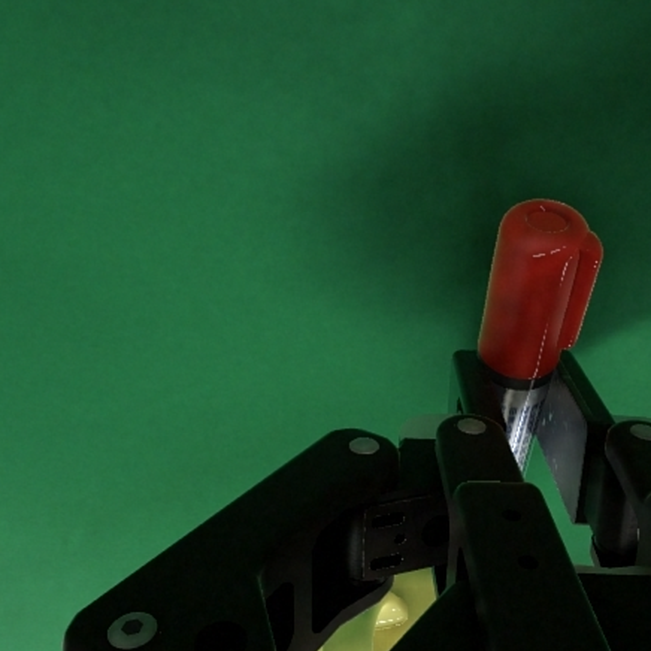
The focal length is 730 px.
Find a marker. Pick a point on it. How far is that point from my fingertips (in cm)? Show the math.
Where the fingertips would meet: at (507, 387), depth ≈ 17.0 cm
Marker: at (562, 245), depth ≈ 13.1 cm
Ahead = object depth - fingertip depth = 13.1 - 17.0 = -3.9 cm
Right of the fingertips ≈ 0.2 cm
Down from the fingertips ≈ -3.1 cm
Total distance = √(ahead² + right² + down²) = √((-3.9)² + 0.2² + (-3.1)²) = 5.0 cm
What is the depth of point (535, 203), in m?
0.14
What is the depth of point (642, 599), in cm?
9.0
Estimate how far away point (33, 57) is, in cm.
13.5
